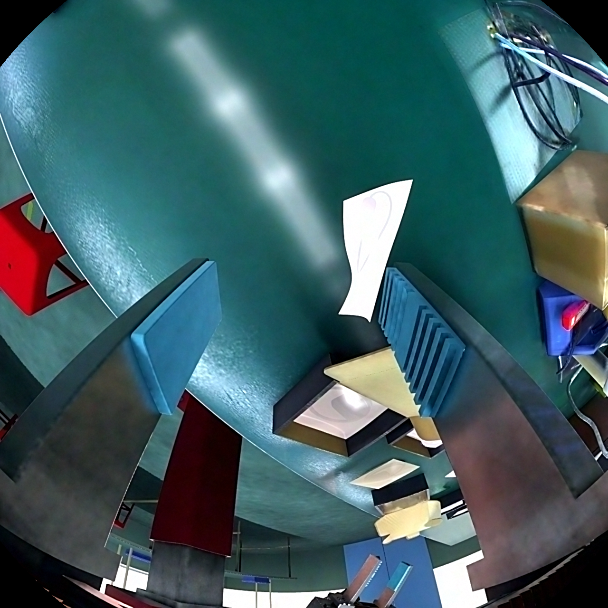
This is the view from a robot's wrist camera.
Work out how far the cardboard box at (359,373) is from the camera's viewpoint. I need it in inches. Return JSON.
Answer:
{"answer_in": 6.8}
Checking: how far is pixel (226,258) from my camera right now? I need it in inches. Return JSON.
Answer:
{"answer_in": 7.2}
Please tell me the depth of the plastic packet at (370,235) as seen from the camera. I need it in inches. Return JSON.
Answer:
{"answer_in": 6.7}
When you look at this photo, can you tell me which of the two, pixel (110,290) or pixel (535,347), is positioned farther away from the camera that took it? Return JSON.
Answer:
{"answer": "pixel (535,347)"}
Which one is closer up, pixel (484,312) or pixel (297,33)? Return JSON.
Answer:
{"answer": "pixel (297,33)"}
